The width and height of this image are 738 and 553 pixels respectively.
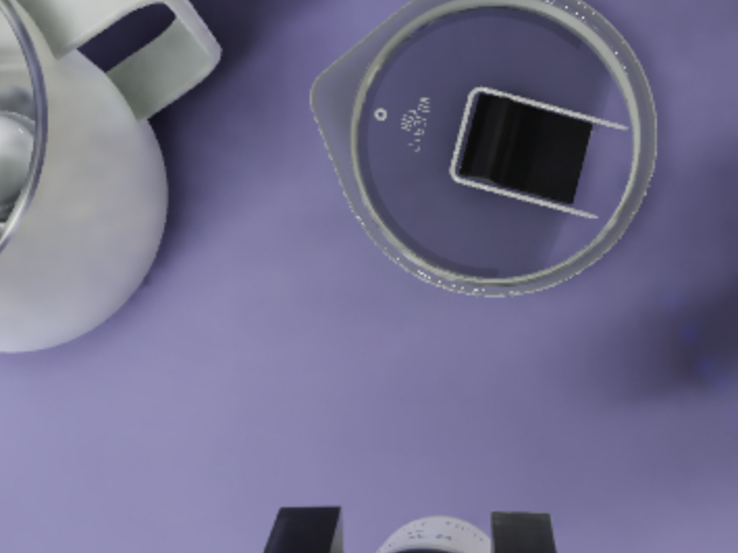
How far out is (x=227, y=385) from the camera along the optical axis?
360 millimetres

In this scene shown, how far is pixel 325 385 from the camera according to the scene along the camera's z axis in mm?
357

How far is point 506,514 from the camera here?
14.8 cm

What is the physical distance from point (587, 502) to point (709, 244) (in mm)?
77

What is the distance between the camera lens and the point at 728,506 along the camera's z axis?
1.128ft

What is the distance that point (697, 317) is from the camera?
1.146 ft

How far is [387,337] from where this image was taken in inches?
14.05

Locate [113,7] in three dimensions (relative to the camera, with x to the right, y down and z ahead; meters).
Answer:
(-0.054, -0.057, 0.283)

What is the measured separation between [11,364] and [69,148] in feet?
0.344

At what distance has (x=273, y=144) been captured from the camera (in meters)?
0.365

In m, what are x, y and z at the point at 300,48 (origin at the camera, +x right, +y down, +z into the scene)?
(-0.019, -0.063, 0.367)

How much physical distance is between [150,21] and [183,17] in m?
0.070

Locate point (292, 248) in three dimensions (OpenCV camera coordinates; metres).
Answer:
(-0.021, -0.008, 0.362)

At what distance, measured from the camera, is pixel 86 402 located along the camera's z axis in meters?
0.363

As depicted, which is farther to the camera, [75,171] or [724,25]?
[724,25]

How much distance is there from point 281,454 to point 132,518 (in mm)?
44

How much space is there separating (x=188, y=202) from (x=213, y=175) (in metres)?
0.010

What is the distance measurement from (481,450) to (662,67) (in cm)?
11.6

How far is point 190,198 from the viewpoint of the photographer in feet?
1.201
